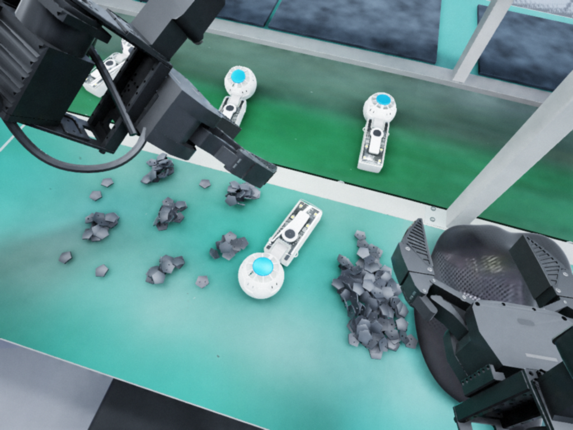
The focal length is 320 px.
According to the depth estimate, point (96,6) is 8.9 inches from the camera.
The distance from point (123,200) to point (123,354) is 9.7 inches.
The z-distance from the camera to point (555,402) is 7.0 inches.
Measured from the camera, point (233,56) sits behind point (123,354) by 12.8 inches.
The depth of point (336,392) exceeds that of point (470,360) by 6.4 inches.
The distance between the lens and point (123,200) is 21.0 inches.
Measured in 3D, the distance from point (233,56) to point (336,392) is 28.1 inches.
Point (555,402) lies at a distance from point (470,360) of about 2.8 inches.
